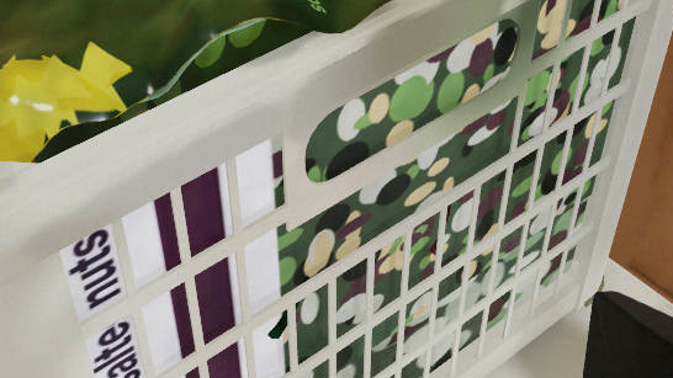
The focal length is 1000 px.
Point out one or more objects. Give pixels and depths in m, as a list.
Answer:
- white snack crate [25, 303]: 0.237 m

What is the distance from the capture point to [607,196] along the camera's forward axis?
17.39 inches

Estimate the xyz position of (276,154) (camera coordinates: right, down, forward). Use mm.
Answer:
(-17, -10, 287)

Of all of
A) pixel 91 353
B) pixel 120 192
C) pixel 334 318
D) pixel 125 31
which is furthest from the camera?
pixel 334 318

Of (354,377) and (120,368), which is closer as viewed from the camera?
(120,368)

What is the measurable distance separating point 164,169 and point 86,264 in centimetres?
4.0

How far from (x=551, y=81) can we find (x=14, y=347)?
0.680 feet

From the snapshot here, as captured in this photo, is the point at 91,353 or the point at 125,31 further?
the point at 91,353

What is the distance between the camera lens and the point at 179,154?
0.783ft

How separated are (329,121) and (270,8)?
0.054 m

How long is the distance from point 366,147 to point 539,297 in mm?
213

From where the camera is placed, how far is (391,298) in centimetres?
38.4

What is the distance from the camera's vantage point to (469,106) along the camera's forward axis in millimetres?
327

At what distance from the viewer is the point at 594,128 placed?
40.2 centimetres

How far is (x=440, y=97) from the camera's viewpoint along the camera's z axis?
32.8 cm

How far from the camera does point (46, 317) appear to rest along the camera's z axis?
0.801ft

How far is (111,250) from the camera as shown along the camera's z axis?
263mm

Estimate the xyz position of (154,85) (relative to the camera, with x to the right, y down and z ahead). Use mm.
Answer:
(-46, -26, 250)
